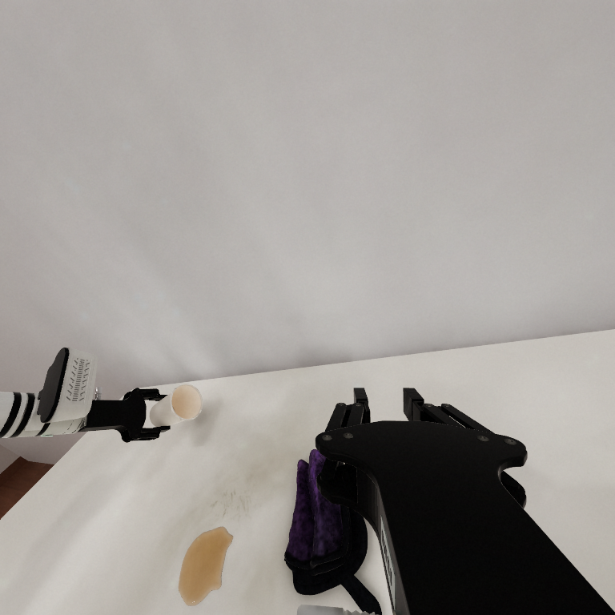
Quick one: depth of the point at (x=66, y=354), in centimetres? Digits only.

34.1

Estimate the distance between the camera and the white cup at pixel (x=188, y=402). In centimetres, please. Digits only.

53.3

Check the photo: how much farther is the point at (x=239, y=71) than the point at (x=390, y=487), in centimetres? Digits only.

21.2

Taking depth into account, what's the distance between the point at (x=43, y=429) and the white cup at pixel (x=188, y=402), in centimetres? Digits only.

21.9

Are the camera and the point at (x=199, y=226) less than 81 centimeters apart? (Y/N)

Y

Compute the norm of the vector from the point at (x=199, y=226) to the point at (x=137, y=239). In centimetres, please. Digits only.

15.3

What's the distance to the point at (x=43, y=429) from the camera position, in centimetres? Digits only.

35.1

